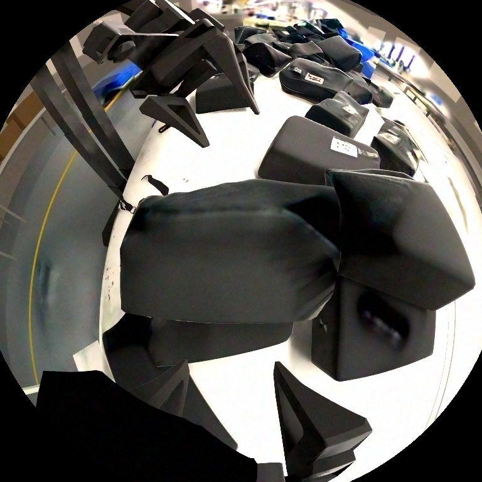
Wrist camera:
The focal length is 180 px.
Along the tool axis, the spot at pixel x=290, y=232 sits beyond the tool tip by 3.1 inches.
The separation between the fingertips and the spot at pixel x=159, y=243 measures 5.2 inches.
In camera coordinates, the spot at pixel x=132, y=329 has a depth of 8.1 inches.
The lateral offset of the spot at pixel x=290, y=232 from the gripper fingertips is 2.1 inches to the right.
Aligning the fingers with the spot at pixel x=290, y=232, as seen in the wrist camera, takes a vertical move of 3.2 inches up.
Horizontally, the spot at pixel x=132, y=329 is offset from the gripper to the left.
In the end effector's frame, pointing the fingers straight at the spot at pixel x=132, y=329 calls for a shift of 5.9 inches to the left and 2.2 inches down.
